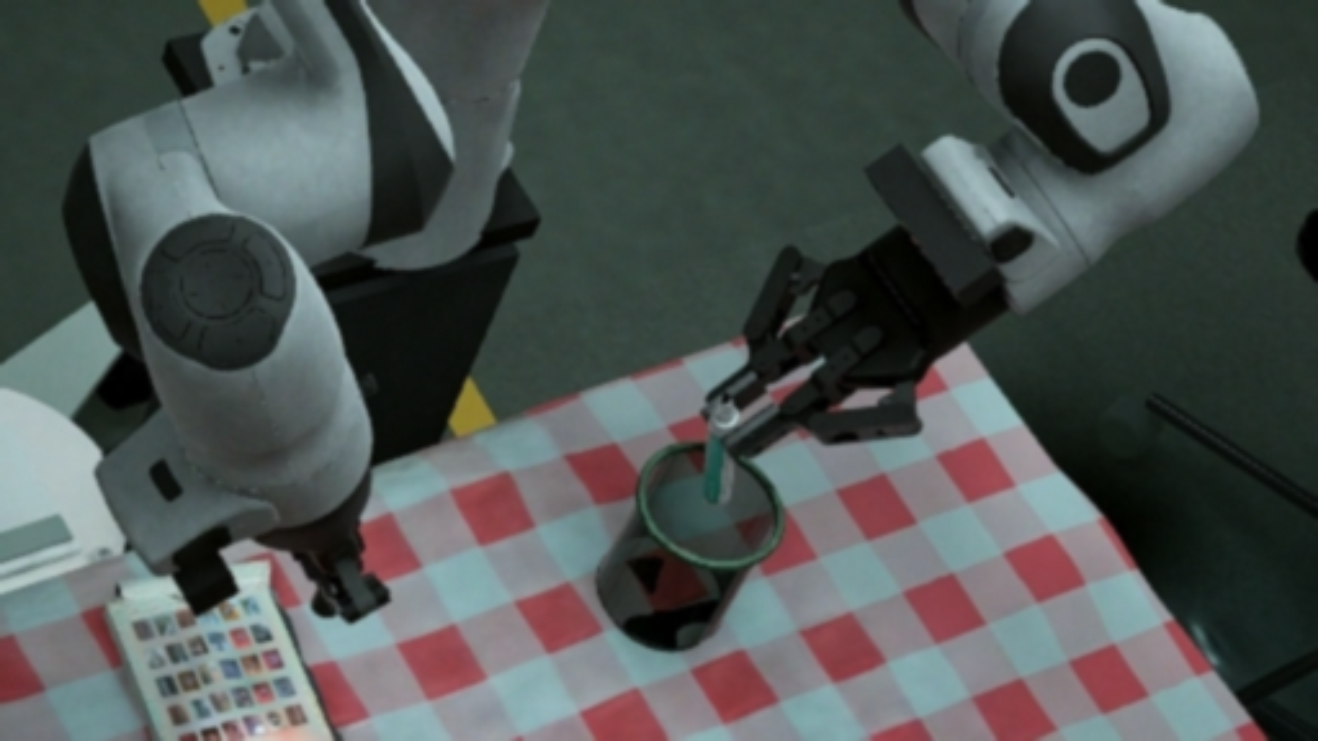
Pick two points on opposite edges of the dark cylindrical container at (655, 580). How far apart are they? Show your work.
Real span: about 7.9 cm
Edges: (625, 520), (749, 576)
Apparent span = sqrt((749 - 625)^2 + (576 - 520)^2) = 136 px
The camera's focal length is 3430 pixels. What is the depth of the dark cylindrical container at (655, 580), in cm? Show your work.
Distance from the camera = focal length * real span / apparent span = 3430 * 7.9 / 136 = 199.2 cm
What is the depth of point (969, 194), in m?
1.818
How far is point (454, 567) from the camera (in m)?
2.030
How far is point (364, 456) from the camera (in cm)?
165.2
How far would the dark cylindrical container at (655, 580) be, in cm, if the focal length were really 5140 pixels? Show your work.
Distance from the camera = focal length * real span / apparent span = 5140 * 7.9 / 136 = 298.6 cm
